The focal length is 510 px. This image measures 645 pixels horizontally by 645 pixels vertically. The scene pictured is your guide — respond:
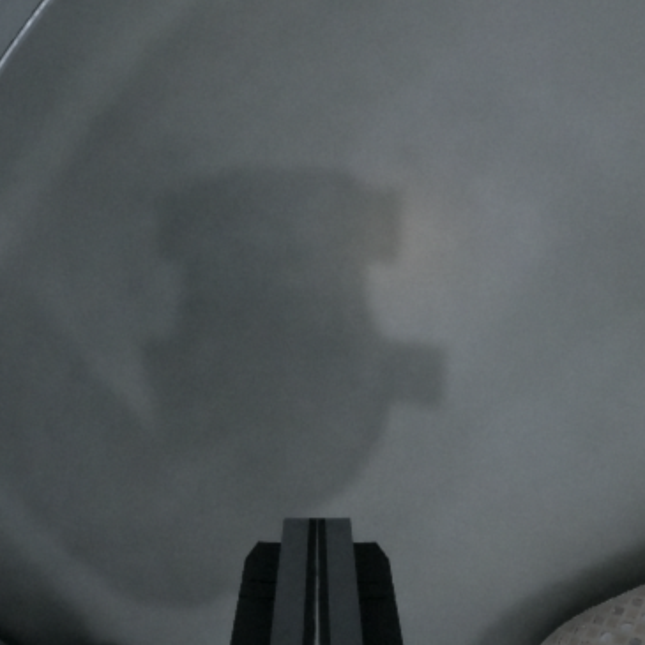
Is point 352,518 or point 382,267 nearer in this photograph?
point 382,267

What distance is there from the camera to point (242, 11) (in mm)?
180

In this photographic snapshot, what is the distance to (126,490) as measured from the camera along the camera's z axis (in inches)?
9.41

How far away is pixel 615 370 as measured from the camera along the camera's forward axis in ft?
0.69

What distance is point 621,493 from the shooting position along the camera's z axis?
229 mm

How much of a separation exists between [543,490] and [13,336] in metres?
0.27

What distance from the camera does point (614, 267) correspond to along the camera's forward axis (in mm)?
200

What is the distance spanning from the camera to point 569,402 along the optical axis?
0.709 ft

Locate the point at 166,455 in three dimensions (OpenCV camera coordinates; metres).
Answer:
(-0.074, 0.066, 0.232)

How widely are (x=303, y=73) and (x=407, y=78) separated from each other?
0.141 feet

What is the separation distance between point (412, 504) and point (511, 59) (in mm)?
206

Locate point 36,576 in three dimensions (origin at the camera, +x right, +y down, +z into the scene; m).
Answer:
(-0.179, 0.172, 0.264)

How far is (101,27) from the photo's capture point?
0.18 metres

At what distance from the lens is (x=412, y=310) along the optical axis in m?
0.21

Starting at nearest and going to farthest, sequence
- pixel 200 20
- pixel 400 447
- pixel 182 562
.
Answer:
pixel 200 20 < pixel 400 447 < pixel 182 562

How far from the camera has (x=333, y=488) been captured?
23.1cm

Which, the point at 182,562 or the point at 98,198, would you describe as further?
the point at 182,562

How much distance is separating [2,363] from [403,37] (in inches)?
9.77

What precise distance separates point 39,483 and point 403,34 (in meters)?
0.29

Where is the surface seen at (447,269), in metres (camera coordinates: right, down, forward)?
(0.052, -0.021, 0.203)

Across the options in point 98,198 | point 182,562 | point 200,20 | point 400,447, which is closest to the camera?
point 200,20

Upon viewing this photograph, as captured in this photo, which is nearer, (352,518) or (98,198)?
(98,198)

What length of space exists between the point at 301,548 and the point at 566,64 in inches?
8.12
